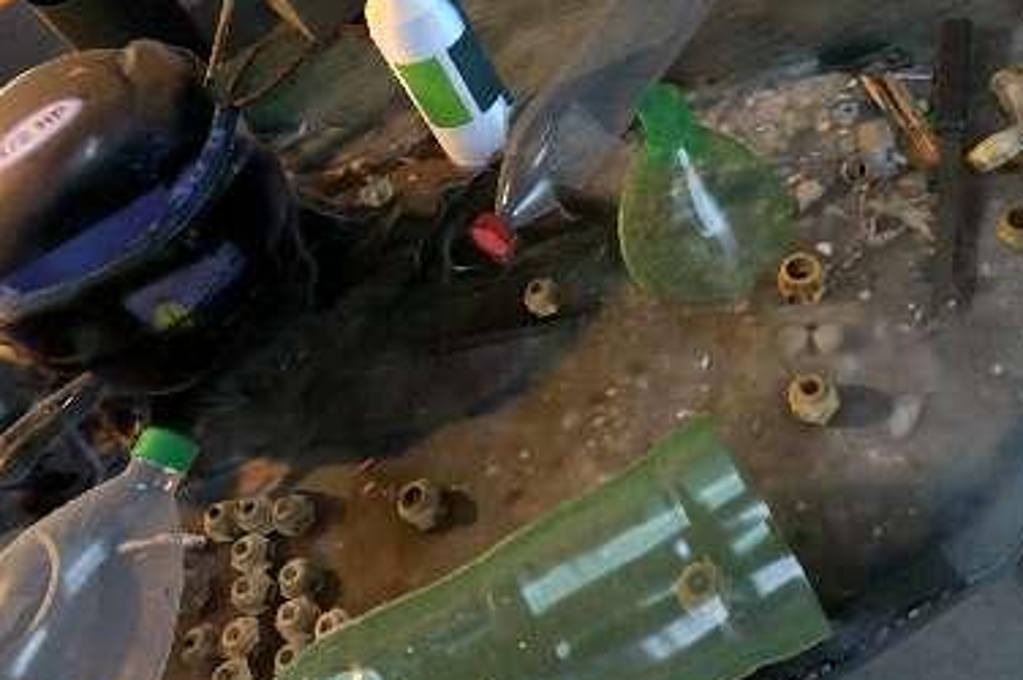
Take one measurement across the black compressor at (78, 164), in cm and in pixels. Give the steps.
Real span ≈ 17.9 cm
Edge pixels: (23, 353), (112, 49)
Span in pixels = √((112 − 23)² + (353 − 49)²) = 317 px
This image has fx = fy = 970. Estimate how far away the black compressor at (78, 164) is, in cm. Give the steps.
Distance = focal length × real span ÷ span in pixels = 970 × 17.9 ÷ 317 = 54.8 cm
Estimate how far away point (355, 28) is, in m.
0.85
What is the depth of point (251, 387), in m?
0.62
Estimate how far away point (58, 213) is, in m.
0.50
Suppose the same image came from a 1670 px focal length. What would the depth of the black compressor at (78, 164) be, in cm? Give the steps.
Distance = focal length × real span ÷ span in pixels = 1670 × 17.9 ÷ 317 = 94.3 cm
